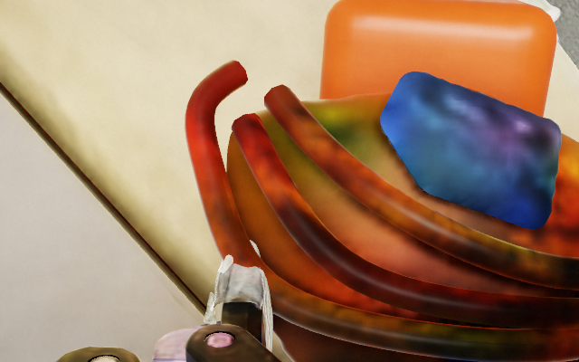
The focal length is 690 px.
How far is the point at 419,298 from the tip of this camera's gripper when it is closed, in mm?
40

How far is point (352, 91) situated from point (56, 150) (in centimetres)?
17.9

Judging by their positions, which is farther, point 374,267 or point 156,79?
point 156,79

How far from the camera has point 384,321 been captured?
0.438ft

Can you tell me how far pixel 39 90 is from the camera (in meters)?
0.30

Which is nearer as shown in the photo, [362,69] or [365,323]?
[365,323]

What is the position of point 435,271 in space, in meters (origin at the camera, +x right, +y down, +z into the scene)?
(0.029, 0.018, 0.139)

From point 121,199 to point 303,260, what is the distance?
181 millimetres

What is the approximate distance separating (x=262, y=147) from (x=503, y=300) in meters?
0.06

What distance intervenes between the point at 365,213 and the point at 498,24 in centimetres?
5.6

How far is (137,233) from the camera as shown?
311mm

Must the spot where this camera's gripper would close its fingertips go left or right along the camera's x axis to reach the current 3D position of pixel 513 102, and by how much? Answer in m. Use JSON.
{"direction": "right", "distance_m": 0.024}

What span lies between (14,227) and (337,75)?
115 mm

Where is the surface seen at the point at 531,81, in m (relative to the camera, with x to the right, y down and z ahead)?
(0.056, -0.023, 0.162)

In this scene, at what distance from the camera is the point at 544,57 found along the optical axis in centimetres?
16.1

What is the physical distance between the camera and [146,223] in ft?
1.02

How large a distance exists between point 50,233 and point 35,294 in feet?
0.09

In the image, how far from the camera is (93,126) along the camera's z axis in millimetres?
302

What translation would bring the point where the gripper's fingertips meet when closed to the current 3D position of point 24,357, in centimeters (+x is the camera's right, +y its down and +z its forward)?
(-10.0, 2.4, 1.6)

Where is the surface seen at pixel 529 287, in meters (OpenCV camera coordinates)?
(0.048, 0.021, 0.138)

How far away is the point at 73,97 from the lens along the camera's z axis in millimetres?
300

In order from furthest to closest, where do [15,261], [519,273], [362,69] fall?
[15,261] > [362,69] > [519,273]

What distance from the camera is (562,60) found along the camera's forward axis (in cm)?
25.5

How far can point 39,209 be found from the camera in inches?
9.05

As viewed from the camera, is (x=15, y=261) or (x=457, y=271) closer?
(x=457, y=271)

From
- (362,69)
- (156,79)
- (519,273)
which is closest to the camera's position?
(519,273)

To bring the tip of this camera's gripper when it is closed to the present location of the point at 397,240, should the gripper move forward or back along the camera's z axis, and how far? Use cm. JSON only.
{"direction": "back", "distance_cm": 3.0}
